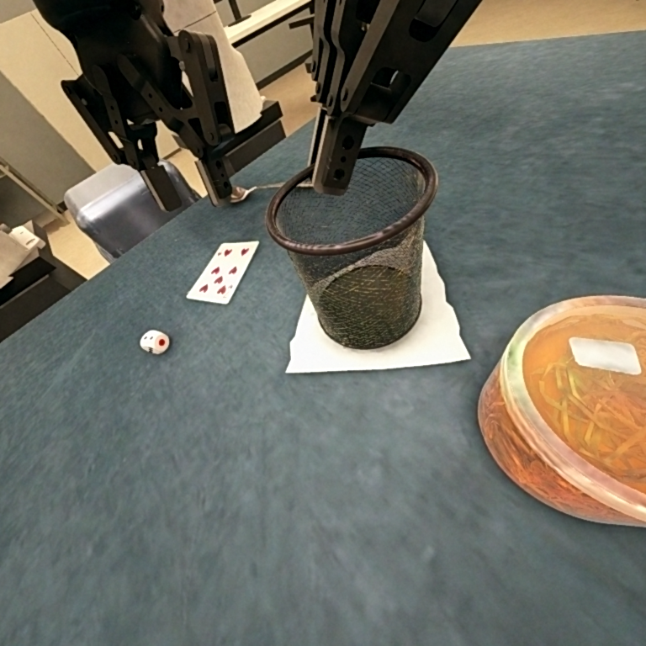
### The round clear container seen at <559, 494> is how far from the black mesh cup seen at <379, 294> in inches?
4.4 inches.

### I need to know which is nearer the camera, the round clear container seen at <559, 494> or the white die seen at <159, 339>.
The round clear container.

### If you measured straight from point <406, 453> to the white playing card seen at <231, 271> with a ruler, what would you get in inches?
9.6 inches.

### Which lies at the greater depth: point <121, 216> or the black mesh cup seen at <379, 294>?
Point <121, 216>.

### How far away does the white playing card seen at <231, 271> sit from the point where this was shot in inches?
11.6 inches.

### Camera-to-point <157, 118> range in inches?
8.0 inches.

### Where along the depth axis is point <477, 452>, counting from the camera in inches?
5.8 inches.

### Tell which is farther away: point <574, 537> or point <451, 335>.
Point <451, 335>.

